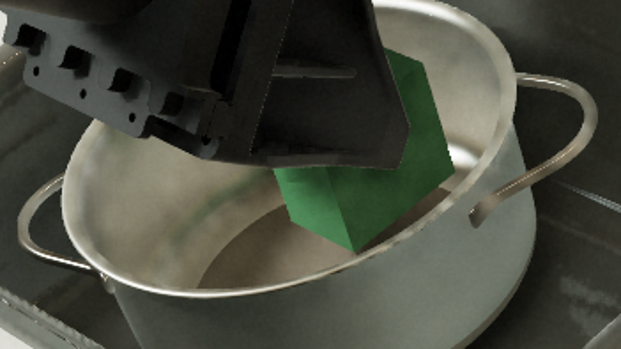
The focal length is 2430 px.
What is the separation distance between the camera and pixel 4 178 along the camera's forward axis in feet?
2.222

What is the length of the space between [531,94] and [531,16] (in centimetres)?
2.4

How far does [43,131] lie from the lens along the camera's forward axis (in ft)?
2.240

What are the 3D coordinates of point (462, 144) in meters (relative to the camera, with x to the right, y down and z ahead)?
(0.042, -0.008, 0.677)

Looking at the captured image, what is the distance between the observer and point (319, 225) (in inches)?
25.55

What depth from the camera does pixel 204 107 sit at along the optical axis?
1.814 ft

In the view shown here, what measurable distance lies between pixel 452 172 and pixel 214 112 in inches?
4.67

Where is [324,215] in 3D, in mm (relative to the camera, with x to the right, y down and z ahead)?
(4, 11, 643)

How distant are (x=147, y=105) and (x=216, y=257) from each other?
0.128 meters

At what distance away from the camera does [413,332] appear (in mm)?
600

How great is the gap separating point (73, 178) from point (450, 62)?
107mm

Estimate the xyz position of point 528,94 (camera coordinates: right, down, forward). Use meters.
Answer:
(0.059, -0.021, 0.660)

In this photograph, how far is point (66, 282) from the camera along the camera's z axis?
2.252 ft

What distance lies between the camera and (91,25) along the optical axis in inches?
22.67

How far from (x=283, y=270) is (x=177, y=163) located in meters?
0.044

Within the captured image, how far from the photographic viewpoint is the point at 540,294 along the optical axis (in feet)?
2.068

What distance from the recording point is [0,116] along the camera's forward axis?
0.675m

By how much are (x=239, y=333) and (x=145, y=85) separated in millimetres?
69

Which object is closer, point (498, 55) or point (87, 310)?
point (498, 55)
